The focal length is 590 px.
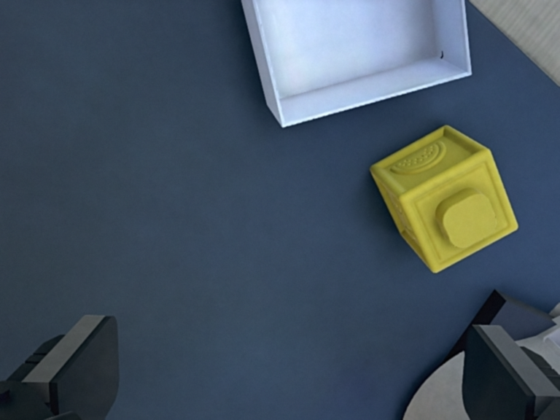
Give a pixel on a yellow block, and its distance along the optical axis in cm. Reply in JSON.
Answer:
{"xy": [454, 216], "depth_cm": 29.5}

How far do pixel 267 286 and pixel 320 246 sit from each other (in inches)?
1.61

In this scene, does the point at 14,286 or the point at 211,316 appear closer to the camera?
the point at 14,286

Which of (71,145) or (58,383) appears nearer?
(58,383)

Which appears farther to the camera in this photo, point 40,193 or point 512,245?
point 512,245

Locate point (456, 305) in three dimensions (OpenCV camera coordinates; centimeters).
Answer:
(11.7, 6.3, 39.3)

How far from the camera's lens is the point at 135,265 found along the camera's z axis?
1.126 feet

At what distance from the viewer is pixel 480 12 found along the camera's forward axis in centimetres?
32.1

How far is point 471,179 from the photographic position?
11.79 inches

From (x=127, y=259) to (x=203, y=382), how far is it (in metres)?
0.100

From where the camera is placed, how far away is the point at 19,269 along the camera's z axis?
0.332 metres

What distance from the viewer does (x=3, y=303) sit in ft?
1.111

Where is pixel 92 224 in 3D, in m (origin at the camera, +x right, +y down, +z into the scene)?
(-0.104, 0.008, 0.329)

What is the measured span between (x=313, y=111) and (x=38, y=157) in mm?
146

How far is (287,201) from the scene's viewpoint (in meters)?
0.344

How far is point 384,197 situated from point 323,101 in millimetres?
82

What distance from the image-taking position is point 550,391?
10.9 centimetres

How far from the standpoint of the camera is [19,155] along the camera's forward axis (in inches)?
12.15
